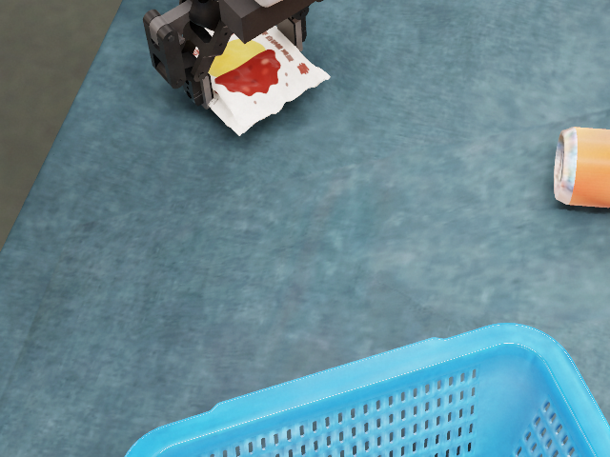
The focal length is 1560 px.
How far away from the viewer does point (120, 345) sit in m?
1.017

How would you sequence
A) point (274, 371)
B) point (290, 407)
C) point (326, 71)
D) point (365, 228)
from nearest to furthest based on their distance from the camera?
1. point (290, 407)
2. point (274, 371)
3. point (365, 228)
4. point (326, 71)

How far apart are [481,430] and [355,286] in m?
0.151

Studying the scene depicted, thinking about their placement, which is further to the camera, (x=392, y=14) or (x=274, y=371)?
(x=392, y=14)

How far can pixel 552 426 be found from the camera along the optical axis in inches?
35.19

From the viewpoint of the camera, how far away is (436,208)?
1.088 m

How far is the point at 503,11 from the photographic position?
3.937 feet

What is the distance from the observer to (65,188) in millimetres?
1090

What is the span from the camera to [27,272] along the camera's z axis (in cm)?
104.9

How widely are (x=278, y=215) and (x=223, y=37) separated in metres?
0.128

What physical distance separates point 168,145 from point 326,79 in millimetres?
124

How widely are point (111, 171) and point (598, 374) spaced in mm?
365

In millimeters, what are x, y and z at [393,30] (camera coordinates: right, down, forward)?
(67, -150, 1186)

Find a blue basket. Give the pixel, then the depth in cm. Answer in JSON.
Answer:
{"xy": [499, 403], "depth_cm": 93.1}

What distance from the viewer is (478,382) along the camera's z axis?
91.4cm

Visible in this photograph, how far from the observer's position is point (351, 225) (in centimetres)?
107.8

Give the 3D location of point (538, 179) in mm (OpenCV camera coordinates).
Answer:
(166, -35, 1105)

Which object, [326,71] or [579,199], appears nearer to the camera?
[579,199]
